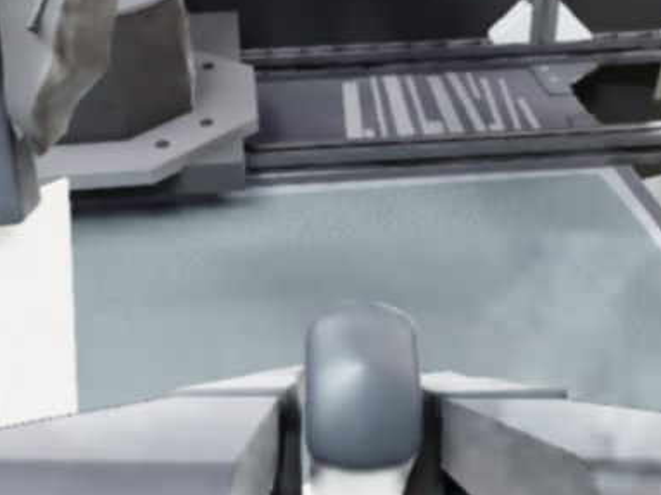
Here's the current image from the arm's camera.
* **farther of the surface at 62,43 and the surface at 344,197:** the surface at 344,197
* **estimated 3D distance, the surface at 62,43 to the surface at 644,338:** 36.8 cm
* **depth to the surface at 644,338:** 45.7 cm
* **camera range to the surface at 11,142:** 15.6 cm
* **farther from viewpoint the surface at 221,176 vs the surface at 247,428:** the surface at 221,176
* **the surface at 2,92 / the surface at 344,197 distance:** 42.8 cm
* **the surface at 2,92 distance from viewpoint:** 15.2 cm
